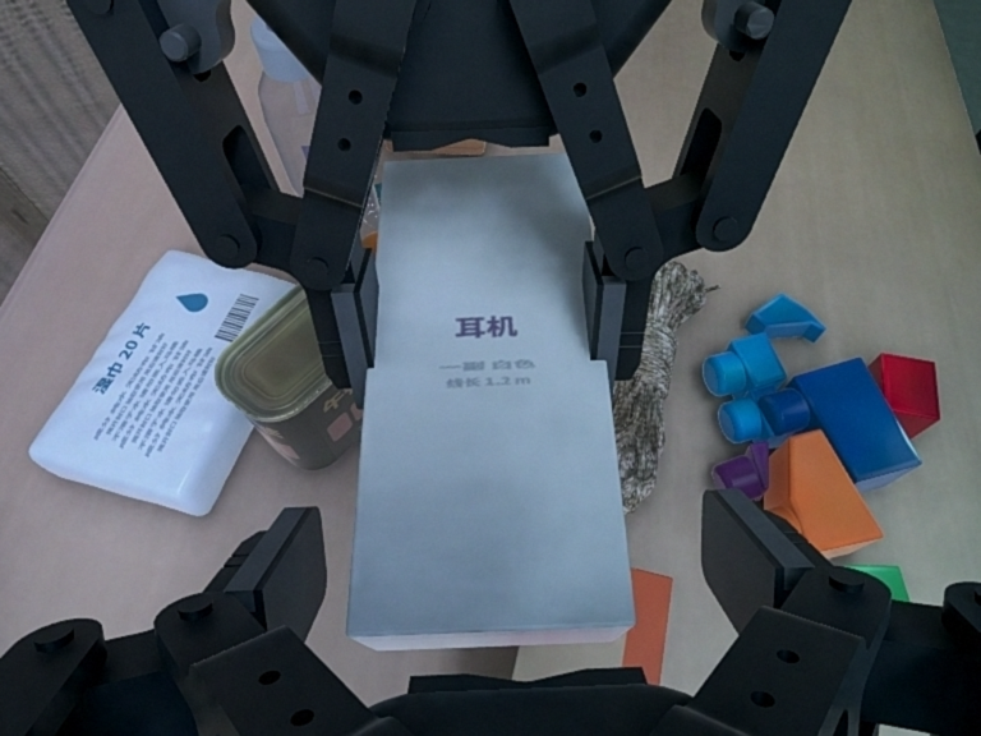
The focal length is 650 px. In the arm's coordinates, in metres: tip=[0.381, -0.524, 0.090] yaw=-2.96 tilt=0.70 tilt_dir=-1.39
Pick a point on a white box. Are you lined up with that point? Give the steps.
White box: at (492, 272)
Going straight down, the gripper lands at: (510, 547)
Offset right in the image ≈ -0.002 m
Offset up in the image ≈ 0.064 m
Image right, in the arm's axes = (cos(yaw), sin(yaw)) = (cos(-2.96), sin(-2.96)) = (-0.984, -0.181)
Image up, in the arm's axes = (-sin(yaw), cos(yaw)) = (0.181, -0.984)
Move = offset right * image right + offset up * image up = -0.002 * (-0.984, -0.181) + 0.064 * (0.181, -0.984) = (0.014, -0.063) m
Target = tip + move = (0.381, -0.524) + (0.014, -0.063) = (0.395, -0.587) m
Distance to move = sqrt(0.014^2 + (-0.063)^2) = 0.065 m
Lined up (within 0.02 m)? 0.065 >= 0.02, so no
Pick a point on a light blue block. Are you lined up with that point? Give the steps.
Light blue block: at (772, 321)
Going straight down, the gripper lands at: (510, 547)
Offset right in the image ≈ 0.176 m
Offset up in the image ≈ 0.176 m
Image right, in the arm's axes = (cos(yaw), sin(yaw)) = (cos(-2.96), sin(-2.96)) = (-0.984, -0.181)
Image up, in the arm's axes = (-sin(yaw), cos(yaw)) = (0.181, -0.984)
Move = offset right * image right + offset up * image up = 0.176 * (-0.984, -0.181) + 0.176 * (0.181, -0.984) = (-0.141, -0.205) m
Target = tip + move = (0.381, -0.524) + (-0.141, -0.205) = (0.240, -0.729) m
Distance to move = sqrt((-0.141)^2 + (-0.205)^2) = 0.249 m
Lined up (within 0.02 m)? 0.249 >= 0.02, so no
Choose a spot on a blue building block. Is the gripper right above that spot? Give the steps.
Blue building block: at (819, 392)
Going straight down, the gripper lands at: (510, 547)
Offset right in the image ≈ 0.181 m
Offset up in the image ≈ 0.115 m
Image right, in the arm's axes = (cos(yaw), sin(yaw)) = (cos(-2.96), sin(-2.96)) = (-0.984, -0.181)
Image up, in the arm's axes = (-sin(yaw), cos(yaw)) = (0.181, -0.984)
Move = offset right * image right + offset up * image up = 0.181 * (-0.984, -0.181) + 0.115 * (0.181, -0.984) = (-0.157, -0.146) m
Target = tip + move = (0.381, -0.524) + (-0.157, -0.146) = (0.224, -0.670) m
Distance to move = sqrt((-0.157)^2 + (-0.146)^2) = 0.214 m
Lined up (within 0.02 m)? 0.214 >= 0.02, so no
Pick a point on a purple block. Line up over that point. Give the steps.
Purple block: at (736, 473)
Going straight down, the gripper lands at: (510, 547)
Offset right in the image ≈ 0.131 m
Offset up in the image ≈ 0.075 m
Image right, in the arm's axes = (cos(yaw), sin(yaw)) = (cos(-2.96), sin(-2.96)) = (-0.984, -0.181)
Image up, in the arm's axes = (-sin(yaw), cos(yaw)) = (0.181, -0.984)
Move = offset right * image right + offset up * image up = 0.131 * (-0.984, -0.181) + 0.075 * (0.181, -0.984) = (-0.115, -0.098) m
Target = tip + move = (0.381, -0.524) + (-0.115, -0.098) = (0.266, -0.622) m
Distance to move = sqrt((-0.115)^2 + (-0.098)^2) = 0.151 m
Lined up to begin with (within 0.02 m)? 0.151 >= 0.02, so no
